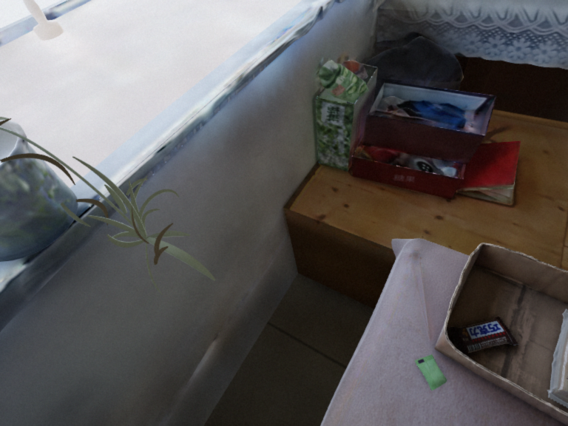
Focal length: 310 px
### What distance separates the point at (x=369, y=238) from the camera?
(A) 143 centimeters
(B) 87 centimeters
B

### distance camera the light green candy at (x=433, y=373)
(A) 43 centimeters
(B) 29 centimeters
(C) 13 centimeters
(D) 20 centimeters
A

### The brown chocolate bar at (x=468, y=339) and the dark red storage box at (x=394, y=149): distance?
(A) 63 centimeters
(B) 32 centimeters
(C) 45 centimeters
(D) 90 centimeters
A

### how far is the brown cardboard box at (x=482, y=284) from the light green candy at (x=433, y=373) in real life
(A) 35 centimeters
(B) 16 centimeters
B

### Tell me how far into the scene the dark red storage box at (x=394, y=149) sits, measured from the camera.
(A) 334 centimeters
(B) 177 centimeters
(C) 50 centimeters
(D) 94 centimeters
D

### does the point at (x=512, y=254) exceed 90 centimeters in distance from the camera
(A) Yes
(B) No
B

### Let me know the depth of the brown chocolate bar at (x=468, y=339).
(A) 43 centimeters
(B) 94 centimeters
A

